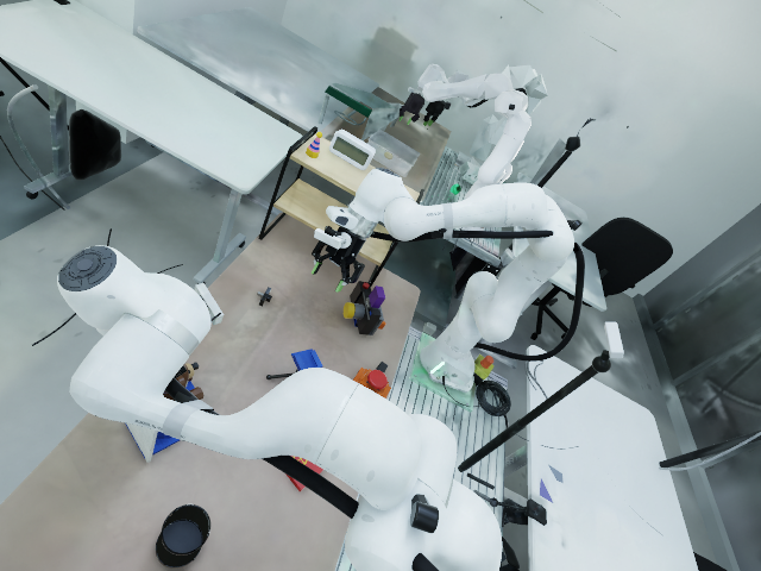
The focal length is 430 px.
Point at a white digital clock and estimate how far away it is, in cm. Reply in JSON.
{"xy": [346, 149], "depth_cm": 132.8}
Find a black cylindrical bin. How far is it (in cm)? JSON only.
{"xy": [171, 541], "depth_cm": 80.4}
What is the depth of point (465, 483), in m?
1.332
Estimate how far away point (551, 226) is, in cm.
109.5
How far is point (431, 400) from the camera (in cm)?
149.7
